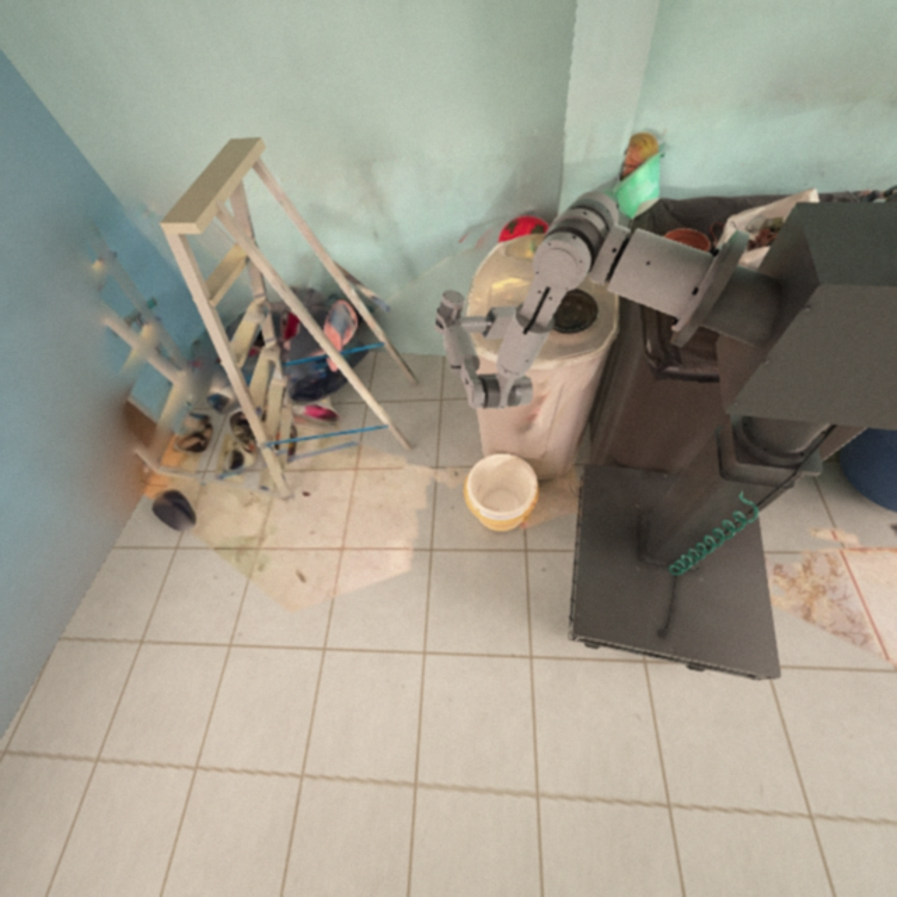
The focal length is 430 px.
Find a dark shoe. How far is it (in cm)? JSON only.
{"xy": [181, 517], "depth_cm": 212.5}
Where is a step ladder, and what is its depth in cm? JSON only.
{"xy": [227, 160], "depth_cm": 128.4}
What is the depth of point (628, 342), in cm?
136.5
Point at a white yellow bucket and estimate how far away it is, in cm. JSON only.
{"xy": [488, 481], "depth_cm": 197.6}
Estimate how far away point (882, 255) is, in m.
0.50
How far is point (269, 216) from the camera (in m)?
1.94
